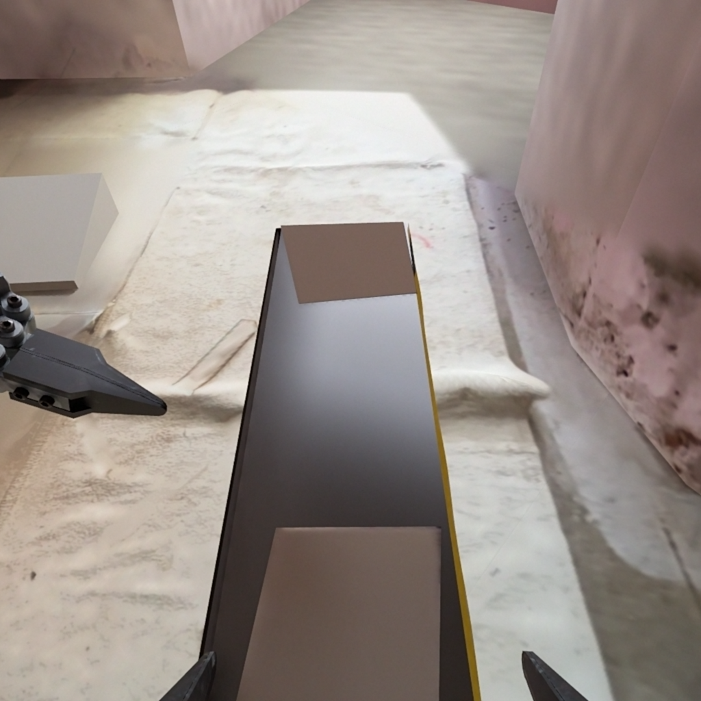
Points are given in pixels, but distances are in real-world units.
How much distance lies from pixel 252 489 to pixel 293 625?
54 mm

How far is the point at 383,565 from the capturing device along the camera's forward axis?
180mm

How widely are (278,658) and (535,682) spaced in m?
0.08

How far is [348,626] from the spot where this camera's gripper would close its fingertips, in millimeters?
7

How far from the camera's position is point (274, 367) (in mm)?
247

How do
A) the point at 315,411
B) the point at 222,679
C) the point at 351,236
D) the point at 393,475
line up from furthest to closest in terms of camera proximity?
the point at 351,236
the point at 315,411
the point at 393,475
the point at 222,679

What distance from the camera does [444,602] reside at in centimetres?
17.1

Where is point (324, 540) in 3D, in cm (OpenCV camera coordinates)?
(-1.0, 7.1, 18.7)

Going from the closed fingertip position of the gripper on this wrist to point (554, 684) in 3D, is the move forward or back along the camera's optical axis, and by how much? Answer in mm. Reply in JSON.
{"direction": "back", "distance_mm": 30}

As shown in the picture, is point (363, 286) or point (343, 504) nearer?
point (343, 504)

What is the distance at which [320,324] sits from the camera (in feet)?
0.88

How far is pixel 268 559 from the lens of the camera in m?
0.18

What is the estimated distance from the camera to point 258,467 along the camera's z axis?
20.9 cm

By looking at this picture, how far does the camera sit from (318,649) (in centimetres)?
16.3

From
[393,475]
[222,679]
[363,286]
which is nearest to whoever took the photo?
[222,679]

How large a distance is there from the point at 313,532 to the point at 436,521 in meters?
0.05

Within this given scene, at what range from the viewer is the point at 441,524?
19.0 centimetres

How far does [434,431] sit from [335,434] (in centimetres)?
4.4

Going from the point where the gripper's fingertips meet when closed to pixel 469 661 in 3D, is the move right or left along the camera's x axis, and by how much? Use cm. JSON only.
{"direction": "right", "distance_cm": 3.4}

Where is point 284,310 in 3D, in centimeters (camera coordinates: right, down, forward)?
(-3.7, -2.2, 27.6)

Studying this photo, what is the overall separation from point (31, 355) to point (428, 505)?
168 millimetres

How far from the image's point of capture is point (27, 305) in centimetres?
21.0

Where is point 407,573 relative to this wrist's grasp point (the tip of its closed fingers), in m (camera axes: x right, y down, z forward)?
(0.015, -0.015, 0.013)

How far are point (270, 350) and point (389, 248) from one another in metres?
0.11

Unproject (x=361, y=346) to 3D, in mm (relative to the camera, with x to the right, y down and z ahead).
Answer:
(6, -2, 256)

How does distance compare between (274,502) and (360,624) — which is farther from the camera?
(274,502)
